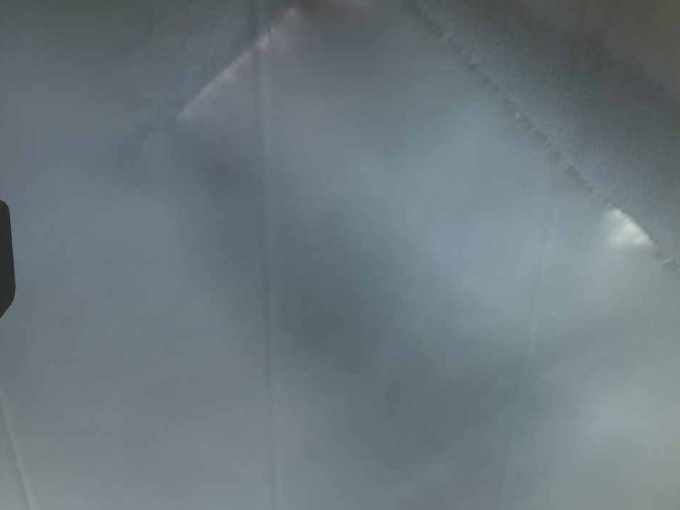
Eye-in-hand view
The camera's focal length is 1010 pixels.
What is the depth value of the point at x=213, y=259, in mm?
About 258 mm
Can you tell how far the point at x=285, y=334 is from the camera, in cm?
About 28 cm
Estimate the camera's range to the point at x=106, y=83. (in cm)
About 22 cm
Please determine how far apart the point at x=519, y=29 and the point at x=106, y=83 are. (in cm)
About 9 cm
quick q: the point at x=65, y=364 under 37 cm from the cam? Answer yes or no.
Yes
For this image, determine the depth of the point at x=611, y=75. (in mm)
About 243 mm
